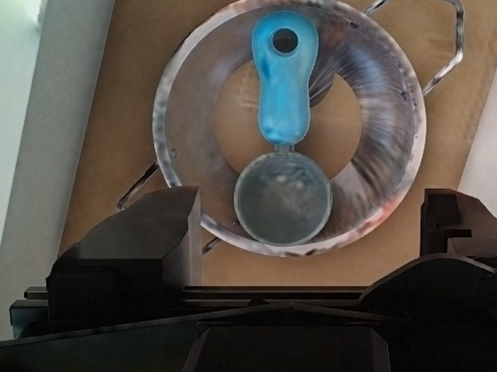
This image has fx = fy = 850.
The gripper needs to line up with the silver metal bowl at (376, 182); what side-to-side move does that take? (in millimetres)
Answer:
Close to 19 millimetres right.
what's the side-to-side gap from the fingers to the surface at (439, 40)
(in millimetres)
Answer:
44 millimetres right to line up with the surface at (439, 40).
which way to nudge the arm for the surface at (235, 238), left or right
Answer:
From what I can see, left.
How much more forward travel do the fingers need to be level with the silver metal bowl at (376, 182)? (in millimetres)
Answer:
Roughly 136 millimetres.
Identify whether the surface at (102, 95) is left or right of the gripper in the image.
Answer:
Looks like left.
Vertically, in the gripper's view, how far is the surface at (102, 95) from the jaws' center line? (in millimetres)
Answer:
Move 14 millimetres up.
how far till the fingertips are even with the surface at (102, 95)
(in millimetres)
Answer:
It's 140 millimetres.
Along the direction of approach, how far does the surface at (235, 238) lie ahead of the tips? (in millimetres)
Answer:
Approximately 119 millimetres.
